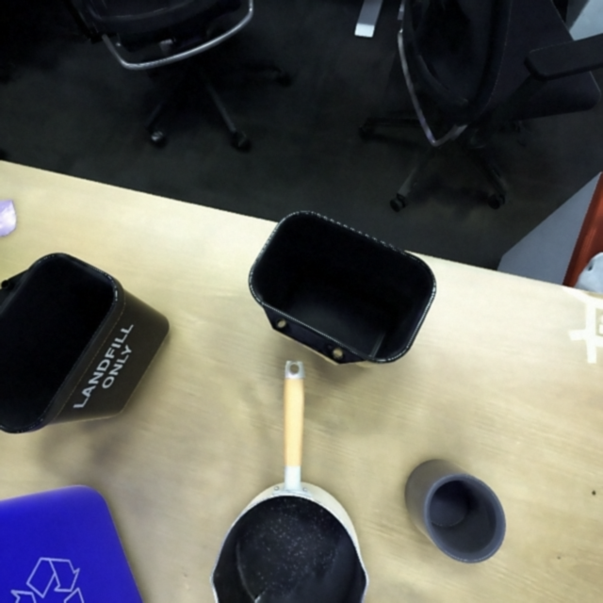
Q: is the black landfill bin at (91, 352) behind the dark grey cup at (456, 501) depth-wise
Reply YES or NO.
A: NO.
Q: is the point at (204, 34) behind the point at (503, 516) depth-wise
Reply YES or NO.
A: YES.
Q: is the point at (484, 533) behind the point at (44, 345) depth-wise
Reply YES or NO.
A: NO.
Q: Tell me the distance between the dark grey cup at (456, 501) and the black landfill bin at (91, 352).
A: 19.0 inches.
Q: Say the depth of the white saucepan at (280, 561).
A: 17.3 inches.
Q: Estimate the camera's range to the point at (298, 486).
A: 15.9 inches.
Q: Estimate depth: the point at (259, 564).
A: 17.4 inches.
